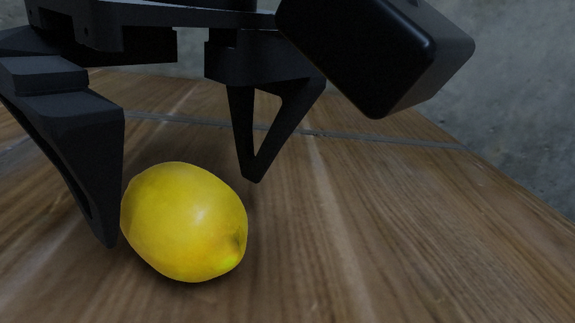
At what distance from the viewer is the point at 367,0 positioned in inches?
2.87

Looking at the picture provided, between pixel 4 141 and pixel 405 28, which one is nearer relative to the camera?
pixel 405 28

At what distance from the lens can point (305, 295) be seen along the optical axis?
18.0 cm

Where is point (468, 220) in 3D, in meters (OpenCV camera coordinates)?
(0.148, 0.048, 0.274)

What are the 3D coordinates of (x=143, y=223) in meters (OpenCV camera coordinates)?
(-0.067, 0.029, 0.155)

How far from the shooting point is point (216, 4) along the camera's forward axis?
12.0 cm

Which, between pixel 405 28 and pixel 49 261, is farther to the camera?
pixel 49 261

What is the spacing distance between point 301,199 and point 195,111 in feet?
0.78

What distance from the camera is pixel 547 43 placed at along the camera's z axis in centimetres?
60.7

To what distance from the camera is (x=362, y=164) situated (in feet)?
1.16

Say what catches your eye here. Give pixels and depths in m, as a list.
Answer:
- yellow lemon [192,208]: 0.153 m

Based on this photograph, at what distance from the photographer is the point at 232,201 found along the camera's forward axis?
0.546ft

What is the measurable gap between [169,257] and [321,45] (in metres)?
0.12

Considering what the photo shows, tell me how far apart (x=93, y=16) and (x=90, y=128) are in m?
0.03

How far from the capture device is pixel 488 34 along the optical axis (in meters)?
0.60

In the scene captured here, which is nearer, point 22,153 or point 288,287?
point 288,287

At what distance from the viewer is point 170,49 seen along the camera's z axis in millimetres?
157

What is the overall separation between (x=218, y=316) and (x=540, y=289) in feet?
0.65
